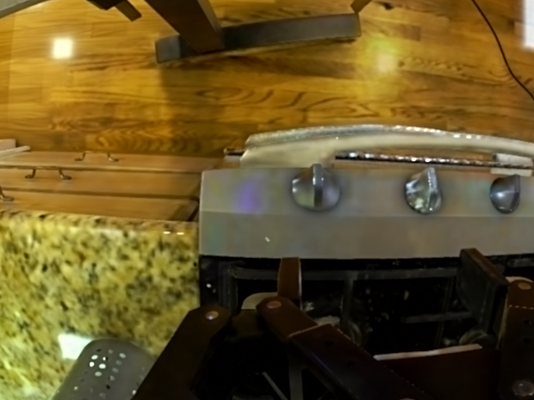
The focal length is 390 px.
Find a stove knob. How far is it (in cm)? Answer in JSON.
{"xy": [310, 193], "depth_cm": 39.4}
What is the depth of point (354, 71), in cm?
128.8
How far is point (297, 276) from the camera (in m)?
0.136
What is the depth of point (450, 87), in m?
1.345
